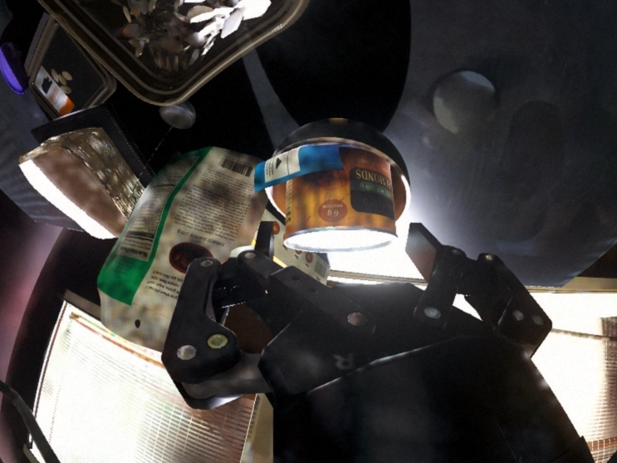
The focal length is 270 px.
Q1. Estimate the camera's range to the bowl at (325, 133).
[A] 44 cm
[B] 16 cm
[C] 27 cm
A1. B

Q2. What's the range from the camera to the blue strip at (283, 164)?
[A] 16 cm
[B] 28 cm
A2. A

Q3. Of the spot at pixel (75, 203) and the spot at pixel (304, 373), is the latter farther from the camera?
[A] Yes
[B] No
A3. B

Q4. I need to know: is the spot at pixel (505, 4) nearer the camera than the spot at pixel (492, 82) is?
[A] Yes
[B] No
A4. A

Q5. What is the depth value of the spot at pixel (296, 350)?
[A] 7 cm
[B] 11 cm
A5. A

